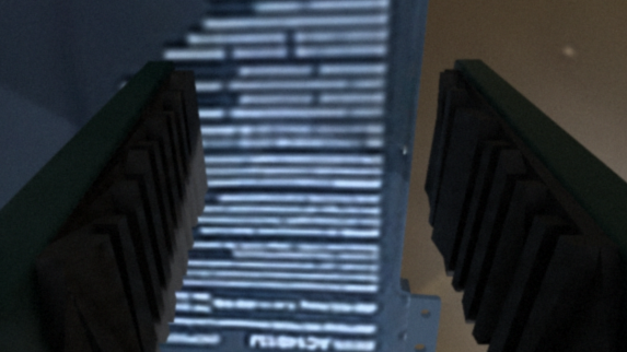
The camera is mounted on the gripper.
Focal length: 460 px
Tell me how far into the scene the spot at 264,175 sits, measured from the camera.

86 mm

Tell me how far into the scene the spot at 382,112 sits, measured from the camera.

80 mm

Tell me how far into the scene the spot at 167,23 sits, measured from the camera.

77 mm

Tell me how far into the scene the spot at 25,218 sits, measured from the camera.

38 mm

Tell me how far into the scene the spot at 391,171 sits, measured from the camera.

84 mm

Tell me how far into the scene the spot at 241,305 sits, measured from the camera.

96 mm

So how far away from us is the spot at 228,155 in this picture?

85 mm

